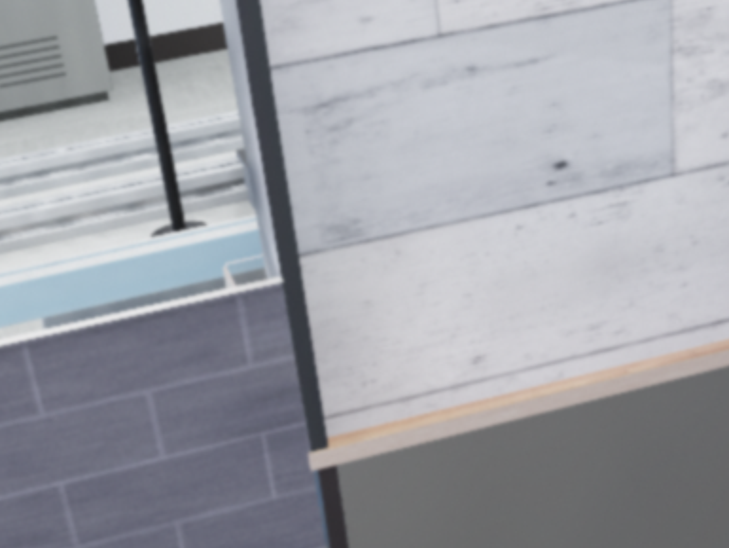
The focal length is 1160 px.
Question: Estimate how far the surface at (173, 126) lies from the surface at (190, 220) in the physical scene.
(A) 7.8 in
(B) 11.1 in
Answer: B

Question: what is distance between the surface at (400, 457) and the surface at (442, 529)
(A) 2.5 in
(B) 1.6 in
(C) 1.0 in
Answer: A

Question: How far from the camera would you say the surface at (616, 429) is?
(A) 98.9 in
(B) 53.8 in
(C) 29.3 in
Answer: C

Question: How far off is the surface at (213, 150) from the surface at (177, 150)?
(A) 0.9 in
(B) 1.8 in
Answer: B

Question: From the camera, how far is the surface at (173, 126)?
(A) 563.3 in
(B) 261.2 in
(C) 56.2 in
(D) 121.1 in
Answer: C

Question: Which sits closer to the camera, the surface at (177, 150) or the surface at (190, 220), in this frame?
(A) the surface at (177, 150)
(B) the surface at (190, 220)
Answer: B

Question: I want the one farther from the camera, the surface at (213, 150) or the surface at (442, 529).
(A) the surface at (213, 150)
(B) the surface at (442, 529)
Answer: A

